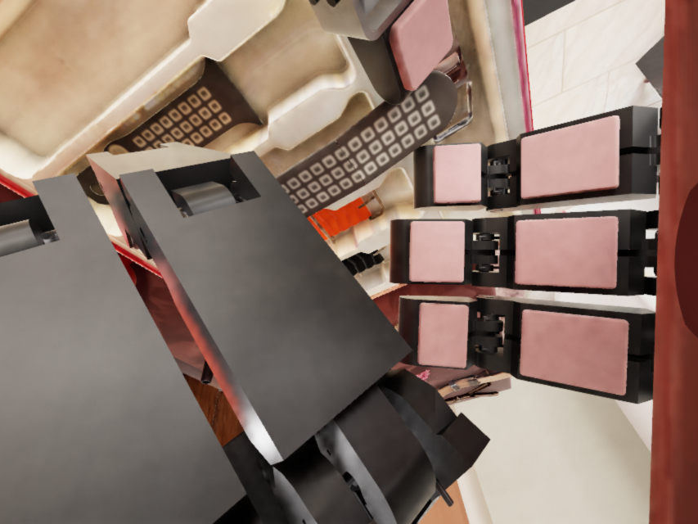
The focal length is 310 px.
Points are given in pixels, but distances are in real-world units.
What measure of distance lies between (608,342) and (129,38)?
0.688 feet

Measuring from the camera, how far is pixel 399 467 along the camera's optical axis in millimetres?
48

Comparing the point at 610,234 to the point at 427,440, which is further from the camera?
the point at 610,234

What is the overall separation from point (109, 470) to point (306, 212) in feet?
0.39

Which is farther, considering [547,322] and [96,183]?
[96,183]

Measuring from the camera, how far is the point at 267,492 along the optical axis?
68 millimetres

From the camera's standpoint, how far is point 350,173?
0.13 meters

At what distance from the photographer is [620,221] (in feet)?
0.33

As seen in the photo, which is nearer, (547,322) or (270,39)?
(547,322)

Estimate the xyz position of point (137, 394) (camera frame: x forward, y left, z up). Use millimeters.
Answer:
(42, 28, -18)

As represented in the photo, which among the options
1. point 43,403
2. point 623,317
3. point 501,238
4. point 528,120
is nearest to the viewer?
point 43,403

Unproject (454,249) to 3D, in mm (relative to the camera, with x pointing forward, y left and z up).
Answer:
(119, -41, 5)

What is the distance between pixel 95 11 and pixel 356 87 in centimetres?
10.4

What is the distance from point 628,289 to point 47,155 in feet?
0.84

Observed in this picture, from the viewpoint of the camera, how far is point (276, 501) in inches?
2.63

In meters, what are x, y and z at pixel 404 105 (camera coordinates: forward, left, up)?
(0.117, -0.021, 0.059)

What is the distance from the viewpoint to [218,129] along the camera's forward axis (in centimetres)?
15.4

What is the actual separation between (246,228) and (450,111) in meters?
0.10

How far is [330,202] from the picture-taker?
14.1 cm

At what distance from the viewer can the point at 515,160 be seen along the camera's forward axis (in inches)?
5.03

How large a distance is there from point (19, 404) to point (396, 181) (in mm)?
179

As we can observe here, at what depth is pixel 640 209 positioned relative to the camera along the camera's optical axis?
1491 mm

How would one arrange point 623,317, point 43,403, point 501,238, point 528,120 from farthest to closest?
point 528,120 → point 501,238 → point 623,317 → point 43,403
